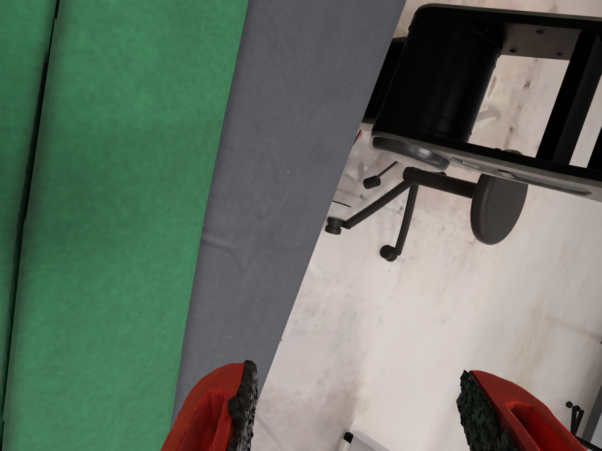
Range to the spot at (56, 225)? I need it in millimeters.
About 214 millimetres from the camera.
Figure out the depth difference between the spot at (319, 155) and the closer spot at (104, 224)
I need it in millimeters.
My estimate is 100 millimetres.
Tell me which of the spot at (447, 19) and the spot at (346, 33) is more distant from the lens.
I'd go with the spot at (447, 19).
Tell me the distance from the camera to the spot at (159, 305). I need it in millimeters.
Looks like 263 millimetres.
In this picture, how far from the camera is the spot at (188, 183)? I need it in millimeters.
Close to 256 millimetres.
